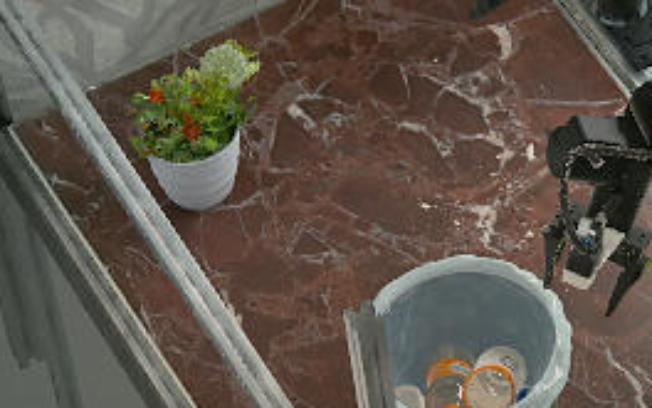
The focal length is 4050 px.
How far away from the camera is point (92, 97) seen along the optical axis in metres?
5.311

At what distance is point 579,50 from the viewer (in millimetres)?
5285

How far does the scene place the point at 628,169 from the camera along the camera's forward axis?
4539 mm

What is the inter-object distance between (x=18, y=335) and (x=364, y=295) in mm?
999

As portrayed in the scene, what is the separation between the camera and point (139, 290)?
16.754 feet

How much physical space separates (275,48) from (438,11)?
0.725 ft

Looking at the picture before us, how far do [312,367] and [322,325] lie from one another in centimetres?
6.5

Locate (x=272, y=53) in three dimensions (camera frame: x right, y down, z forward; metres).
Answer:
(-0.070, -0.198, 5.331)

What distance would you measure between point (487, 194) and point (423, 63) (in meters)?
0.238

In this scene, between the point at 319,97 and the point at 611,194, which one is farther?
the point at 319,97

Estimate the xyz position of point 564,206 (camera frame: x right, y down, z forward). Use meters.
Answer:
(0.260, 0.003, 4.417)

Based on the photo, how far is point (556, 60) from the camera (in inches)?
207.80

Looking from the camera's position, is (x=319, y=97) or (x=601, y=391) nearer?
(x=601, y=391)

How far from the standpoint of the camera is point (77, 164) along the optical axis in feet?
17.202

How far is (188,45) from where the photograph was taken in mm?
5352

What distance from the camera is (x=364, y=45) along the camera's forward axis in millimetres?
5325

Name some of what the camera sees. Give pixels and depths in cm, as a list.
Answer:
- white flower pot (203, 154): 510.9 cm

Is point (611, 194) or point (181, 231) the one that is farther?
point (181, 231)
